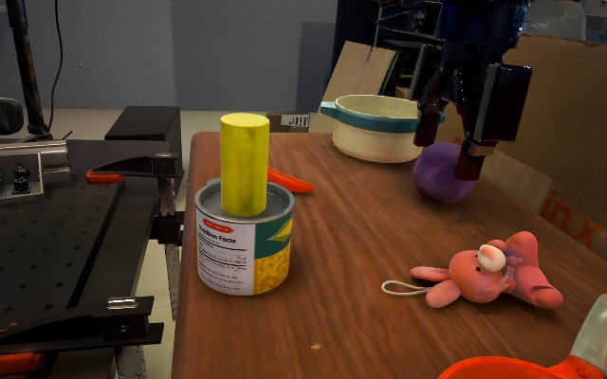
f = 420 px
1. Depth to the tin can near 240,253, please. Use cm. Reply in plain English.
About 25.6 centimeters.
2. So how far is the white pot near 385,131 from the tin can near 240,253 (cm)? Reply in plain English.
I get 29.3 centimeters.
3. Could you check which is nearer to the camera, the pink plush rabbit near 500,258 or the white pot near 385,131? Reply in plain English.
The pink plush rabbit, by the look of it.
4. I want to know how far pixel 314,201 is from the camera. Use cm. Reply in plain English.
Approximately 40.6 centimeters.
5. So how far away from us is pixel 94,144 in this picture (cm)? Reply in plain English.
It's about 62.2 centimeters away.
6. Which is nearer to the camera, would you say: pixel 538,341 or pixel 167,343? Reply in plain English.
Pixel 538,341 is nearer the lens.
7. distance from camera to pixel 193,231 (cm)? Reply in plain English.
The camera is 33.8 centimeters from pixel 193,231.
